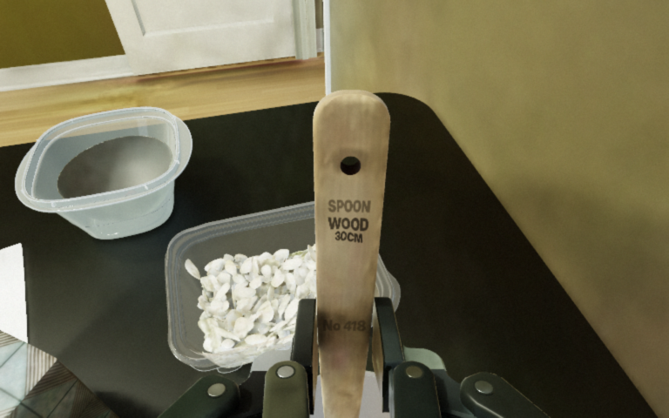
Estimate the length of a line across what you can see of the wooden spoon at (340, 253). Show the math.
Actual size: about 2.1 cm
Opposite edges: (315, 253), (378, 253)
Apparent size = 378 - 315 = 63 px
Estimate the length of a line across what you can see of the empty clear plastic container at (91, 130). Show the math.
Actual size: about 16.8 cm
Opposite edges: (43, 134), (173, 193)
Apparent size = sqrt((173 - 43)^2 + (193 - 134)^2) = 143 px
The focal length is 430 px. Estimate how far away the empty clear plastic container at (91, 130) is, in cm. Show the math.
Depth = focal length * actual size / apparent size = 430 * 16.8 / 143 = 50.5 cm
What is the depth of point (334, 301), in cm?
15.7
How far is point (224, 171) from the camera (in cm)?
56.8
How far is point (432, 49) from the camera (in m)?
0.65
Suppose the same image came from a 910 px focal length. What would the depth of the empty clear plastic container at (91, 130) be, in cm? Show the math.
Depth = focal length * actual size / apparent size = 910 * 16.8 / 143 = 106.9 cm
